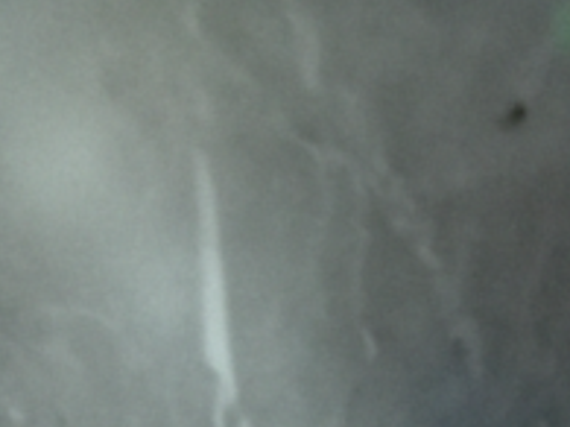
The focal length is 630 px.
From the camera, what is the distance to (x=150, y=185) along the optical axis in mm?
62

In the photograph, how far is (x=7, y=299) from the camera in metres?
0.070

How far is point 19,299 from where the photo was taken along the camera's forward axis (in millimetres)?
70

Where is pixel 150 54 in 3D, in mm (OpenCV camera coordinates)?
(-12, -13, 56)

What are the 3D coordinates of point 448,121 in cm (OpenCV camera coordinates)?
(1.4, -0.8, 5.7)

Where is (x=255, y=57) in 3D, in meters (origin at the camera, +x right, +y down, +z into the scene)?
(-0.003, -0.013, 0.056)

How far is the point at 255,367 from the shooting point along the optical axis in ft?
0.236

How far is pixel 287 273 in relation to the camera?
6.6 cm

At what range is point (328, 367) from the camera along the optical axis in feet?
0.233

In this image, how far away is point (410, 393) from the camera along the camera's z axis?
0.072 metres

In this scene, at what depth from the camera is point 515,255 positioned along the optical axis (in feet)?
0.205

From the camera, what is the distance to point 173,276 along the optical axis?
6.7 centimetres
